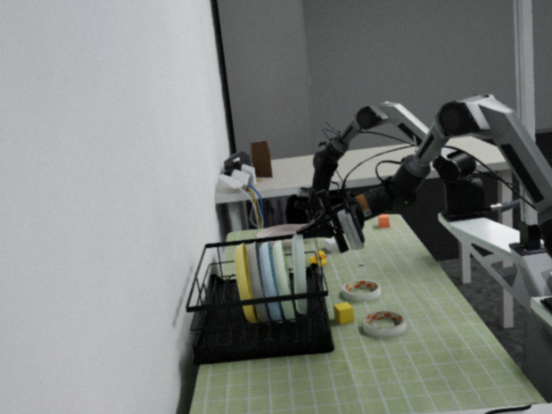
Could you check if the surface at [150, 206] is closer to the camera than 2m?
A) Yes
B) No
A
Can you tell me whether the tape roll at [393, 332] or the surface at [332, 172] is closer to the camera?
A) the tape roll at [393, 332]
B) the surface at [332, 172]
A
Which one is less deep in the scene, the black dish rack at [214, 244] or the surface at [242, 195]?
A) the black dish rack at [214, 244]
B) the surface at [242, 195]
A
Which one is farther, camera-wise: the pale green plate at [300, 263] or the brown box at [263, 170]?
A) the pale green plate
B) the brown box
B
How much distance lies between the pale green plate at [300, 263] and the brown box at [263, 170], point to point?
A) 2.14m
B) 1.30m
B
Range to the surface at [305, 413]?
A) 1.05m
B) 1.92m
A
